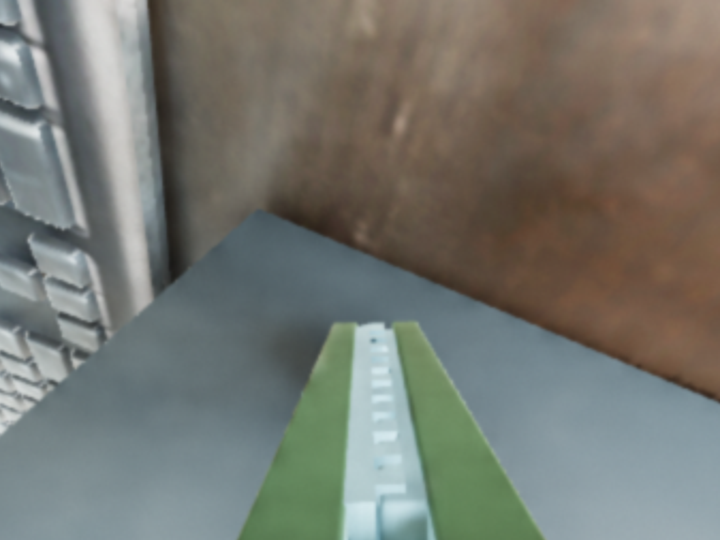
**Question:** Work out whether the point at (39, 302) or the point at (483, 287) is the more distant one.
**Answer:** the point at (39, 302)

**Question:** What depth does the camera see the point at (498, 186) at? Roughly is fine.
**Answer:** 10 cm

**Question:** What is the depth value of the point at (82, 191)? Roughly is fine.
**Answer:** 15 cm

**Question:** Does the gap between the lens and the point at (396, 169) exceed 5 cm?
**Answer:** yes

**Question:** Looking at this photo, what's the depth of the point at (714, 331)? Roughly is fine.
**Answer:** 10 cm

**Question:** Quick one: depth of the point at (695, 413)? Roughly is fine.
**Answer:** 10 cm

